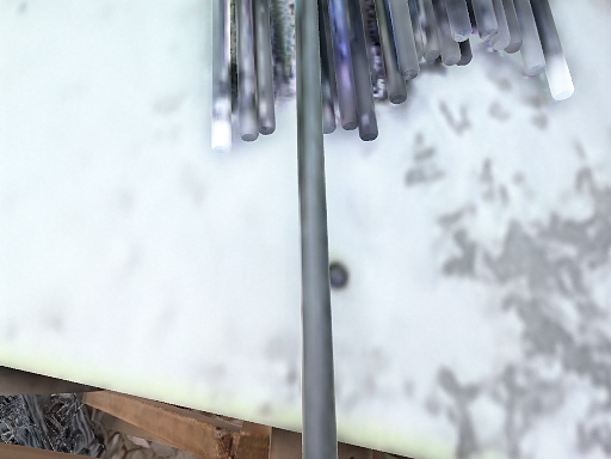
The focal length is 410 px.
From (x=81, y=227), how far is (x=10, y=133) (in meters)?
0.05

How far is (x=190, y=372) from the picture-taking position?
127 millimetres

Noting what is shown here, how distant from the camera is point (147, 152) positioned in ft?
0.49

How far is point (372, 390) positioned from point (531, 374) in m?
0.05

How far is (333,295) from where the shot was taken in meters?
0.13

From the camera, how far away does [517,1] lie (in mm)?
160

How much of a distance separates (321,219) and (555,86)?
4.44 inches

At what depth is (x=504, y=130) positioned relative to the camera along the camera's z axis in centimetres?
15.3

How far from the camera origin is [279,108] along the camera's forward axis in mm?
157

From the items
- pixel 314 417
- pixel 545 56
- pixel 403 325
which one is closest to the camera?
pixel 314 417

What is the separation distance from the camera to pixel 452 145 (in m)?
0.15

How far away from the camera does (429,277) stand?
0.14 metres

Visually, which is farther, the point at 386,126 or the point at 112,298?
the point at 386,126

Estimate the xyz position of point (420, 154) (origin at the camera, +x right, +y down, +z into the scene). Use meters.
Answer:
(0.042, -0.027, 0.150)

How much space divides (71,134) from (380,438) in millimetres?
149

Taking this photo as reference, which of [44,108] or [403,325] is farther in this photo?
[44,108]

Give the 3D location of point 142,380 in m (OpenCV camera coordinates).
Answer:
(-0.050, 0.046, 0.126)
